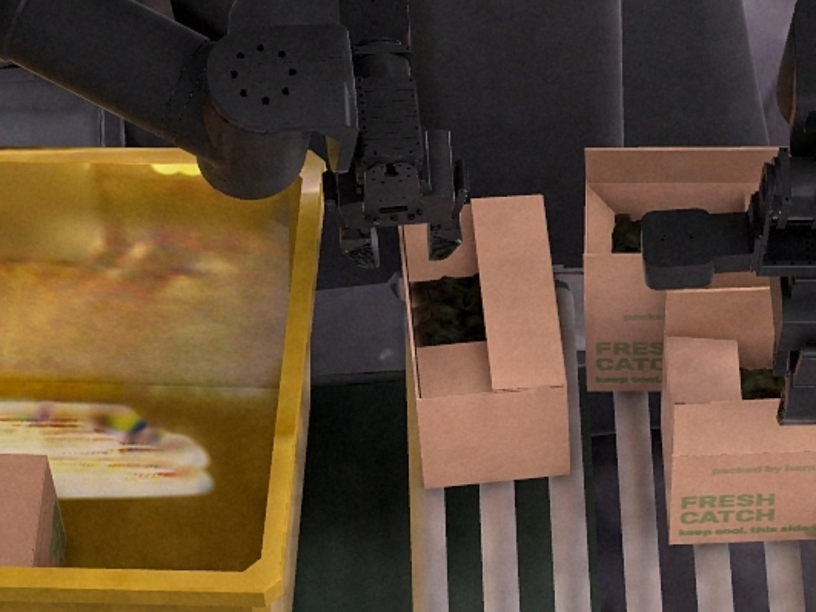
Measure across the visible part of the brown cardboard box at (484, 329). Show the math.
True size ≈ 21.6 cm
Edge pixels: (471, 198), (500, 480)
Size in the image = √((500 - 471)² + (480 - 198)²) = 283 px
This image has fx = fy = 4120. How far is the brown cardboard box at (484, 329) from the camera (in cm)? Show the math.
Depth = focal length · true size / size in the image = 4120 · 21.6 / 283 = 314.5 cm
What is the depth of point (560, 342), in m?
3.06
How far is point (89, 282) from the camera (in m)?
3.27
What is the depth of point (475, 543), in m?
3.31
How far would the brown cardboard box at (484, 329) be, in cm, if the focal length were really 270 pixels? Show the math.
Depth = focal length · true size / size in the image = 270 · 21.6 / 283 = 20.6 cm
